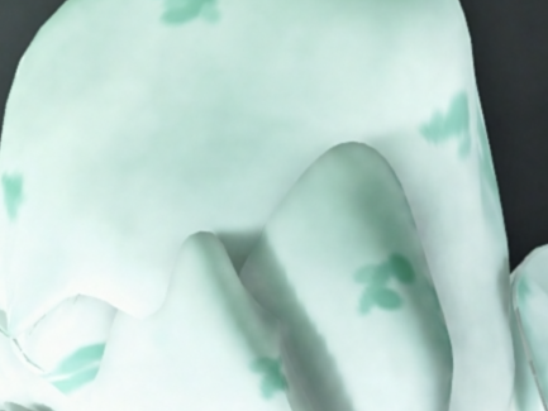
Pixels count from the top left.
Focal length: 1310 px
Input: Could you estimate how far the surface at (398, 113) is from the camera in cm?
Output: 13.8
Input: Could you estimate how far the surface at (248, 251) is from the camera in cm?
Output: 14.0
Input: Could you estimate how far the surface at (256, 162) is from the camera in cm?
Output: 13.9
